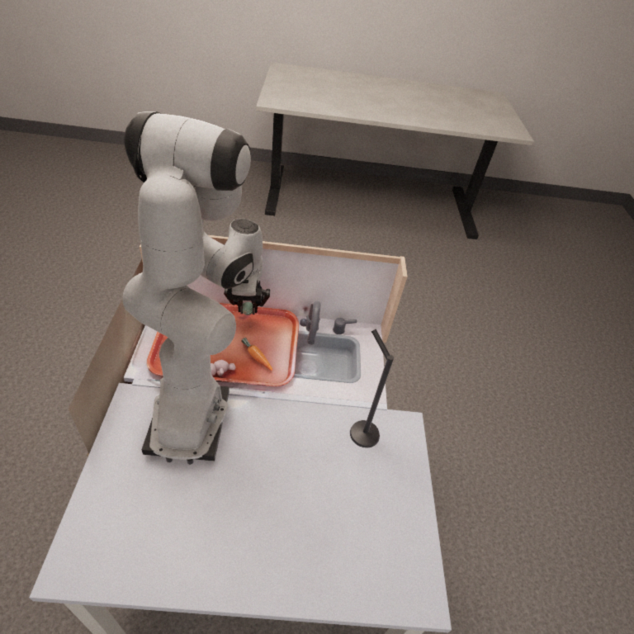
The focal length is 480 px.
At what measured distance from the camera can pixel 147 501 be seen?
107.3 centimetres

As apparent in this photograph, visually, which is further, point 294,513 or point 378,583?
point 294,513

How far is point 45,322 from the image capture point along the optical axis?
2.356m

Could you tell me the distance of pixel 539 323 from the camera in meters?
2.750

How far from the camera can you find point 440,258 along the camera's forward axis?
3.086 meters

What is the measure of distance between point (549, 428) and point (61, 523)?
6.706 feet

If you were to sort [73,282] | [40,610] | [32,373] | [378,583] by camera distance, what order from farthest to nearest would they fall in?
[73,282] > [32,373] > [40,610] > [378,583]

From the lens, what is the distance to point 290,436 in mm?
1228

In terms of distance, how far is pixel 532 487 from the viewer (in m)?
2.012

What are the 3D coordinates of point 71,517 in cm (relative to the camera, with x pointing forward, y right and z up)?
(103.2, -53.3, -43.4)

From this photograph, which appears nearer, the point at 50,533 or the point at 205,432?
the point at 205,432

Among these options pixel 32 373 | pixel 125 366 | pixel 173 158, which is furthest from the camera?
pixel 32 373

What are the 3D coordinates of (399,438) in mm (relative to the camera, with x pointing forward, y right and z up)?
(1258, 217, -322)

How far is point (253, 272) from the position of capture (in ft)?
4.133

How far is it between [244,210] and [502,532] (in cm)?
241.3

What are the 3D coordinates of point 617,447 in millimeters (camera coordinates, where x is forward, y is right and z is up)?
(2200, 1387, -605)

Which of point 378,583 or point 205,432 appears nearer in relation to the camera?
point 378,583

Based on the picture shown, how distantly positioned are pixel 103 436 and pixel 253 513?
16.52 inches

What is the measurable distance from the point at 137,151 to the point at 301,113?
2083mm

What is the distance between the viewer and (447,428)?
217.5 centimetres

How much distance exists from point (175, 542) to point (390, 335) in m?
1.727

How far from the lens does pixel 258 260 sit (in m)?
1.252

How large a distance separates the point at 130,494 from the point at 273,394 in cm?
42.7
